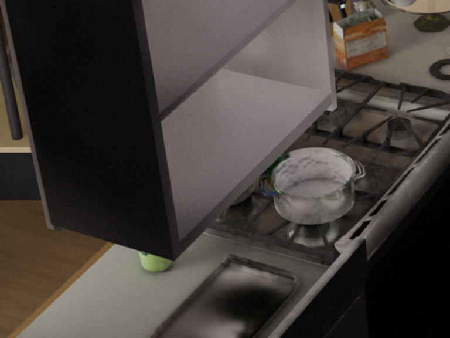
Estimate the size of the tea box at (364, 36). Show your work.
Actual size ≈ 15.6 cm
Opposite edges: (335, 46), (386, 30)
Apparent size = sqrt((386 - 335)^2 + (46 - 30)^2) = 53 px
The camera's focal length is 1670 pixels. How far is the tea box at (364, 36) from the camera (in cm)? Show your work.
Distance from the camera = focal length * actual size / apparent size = 1670 * 15.6 / 53 = 491.5 cm
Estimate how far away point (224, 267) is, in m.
4.068
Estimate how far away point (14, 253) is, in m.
5.770
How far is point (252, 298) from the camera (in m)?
3.955
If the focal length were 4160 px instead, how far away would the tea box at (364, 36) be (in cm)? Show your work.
Distance from the camera = focal length * actual size / apparent size = 4160 * 15.6 / 53 = 1224.5 cm
